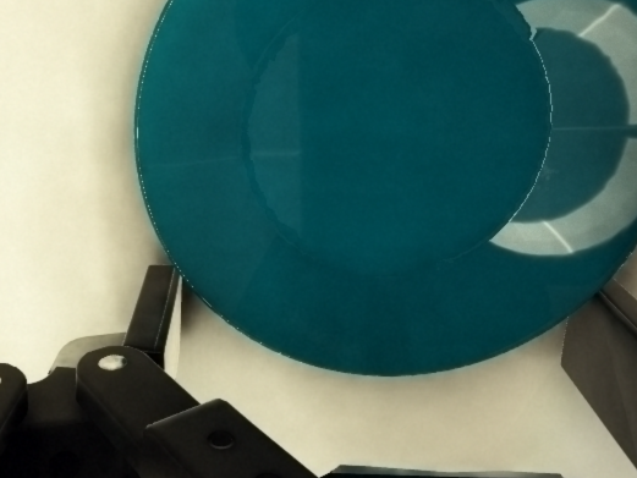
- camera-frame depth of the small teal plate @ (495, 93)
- approx. 15 centimetres
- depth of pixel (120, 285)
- approx. 16 centimetres
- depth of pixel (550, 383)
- approx. 17 centimetres
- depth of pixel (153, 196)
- approx. 14 centimetres
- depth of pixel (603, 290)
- approx. 15 centimetres
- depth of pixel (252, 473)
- approx. 9 centimetres
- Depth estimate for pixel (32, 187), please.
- approx. 15 centimetres
